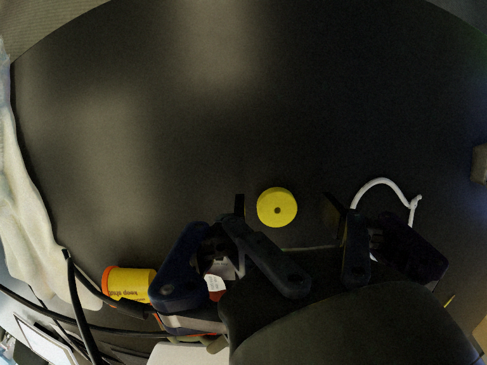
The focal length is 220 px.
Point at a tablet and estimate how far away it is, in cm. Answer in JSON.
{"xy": [66, 350], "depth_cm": 30.6}
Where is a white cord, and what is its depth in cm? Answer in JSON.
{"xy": [383, 180], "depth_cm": 17.3}
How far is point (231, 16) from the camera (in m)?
0.13
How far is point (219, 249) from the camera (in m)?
0.12
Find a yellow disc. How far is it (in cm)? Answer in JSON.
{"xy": [276, 212], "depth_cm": 17.8}
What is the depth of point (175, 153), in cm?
17.2
